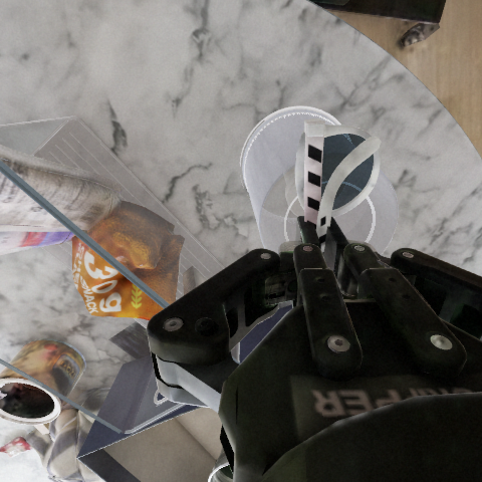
**Question:** The surface at 362,115: how do the jaws need to move on all three axes to get there?
A. left 7 centimeters, down 5 centimeters, forward 15 centimeters
B. right 7 centimeters, up 5 centimeters, forward 15 centimeters
C. right 7 centimeters, down 5 centimeters, forward 15 centimeters
D. left 7 centimeters, up 5 centimeters, forward 15 centimeters
**Answer:** B

**Question:** Vertically, in the gripper's view, how far is the surface at 75,28 from the jaws' center line?
A. down 12 centimeters
B. up 12 centimeters
**Answer:** B

**Question:** How far ahead along the tool axis is the surface at 75,28 from the TCP?
A. 15 centimeters
B. 8 centimeters
**Answer:** A

